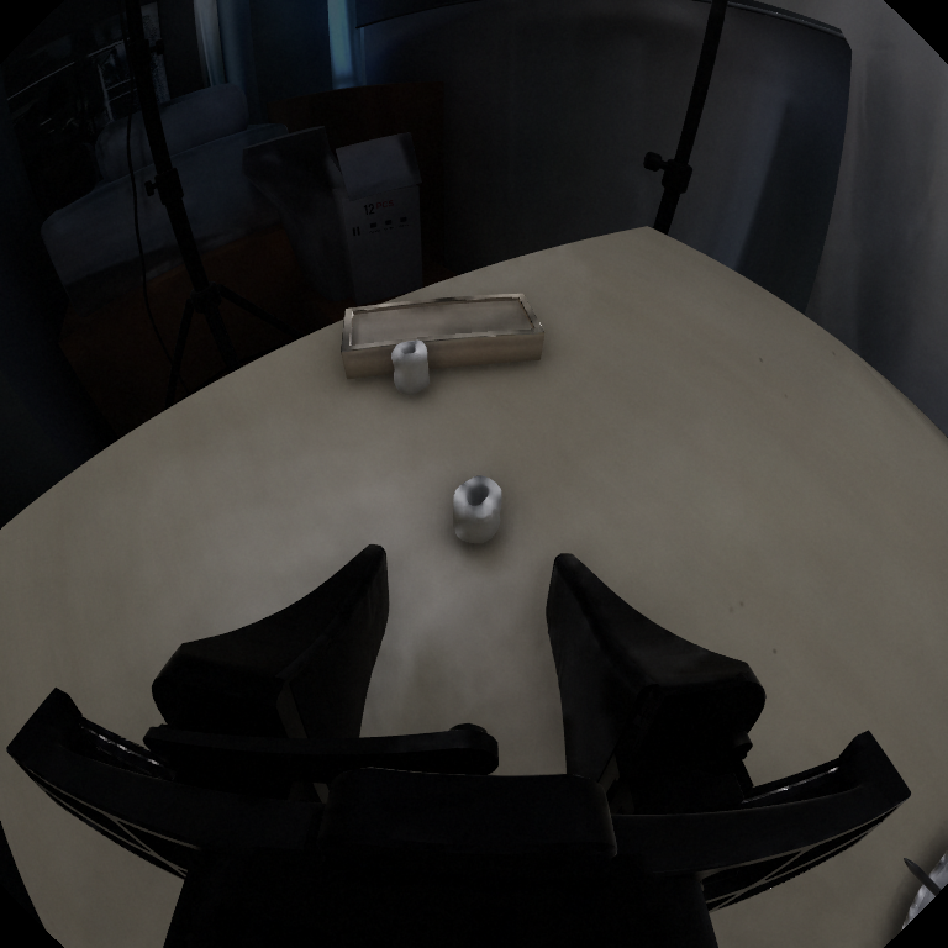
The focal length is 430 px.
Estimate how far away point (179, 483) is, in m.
0.183
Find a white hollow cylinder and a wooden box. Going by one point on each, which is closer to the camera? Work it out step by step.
White hollow cylinder: at (472, 507), depth ≈ 15.2 cm
Wooden box: at (488, 316), depth ≈ 23.9 cm
Comparison: 15.2 < 23.9
Closer: white hollow cylinder
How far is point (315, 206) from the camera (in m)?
0.859
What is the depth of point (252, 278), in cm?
106.1
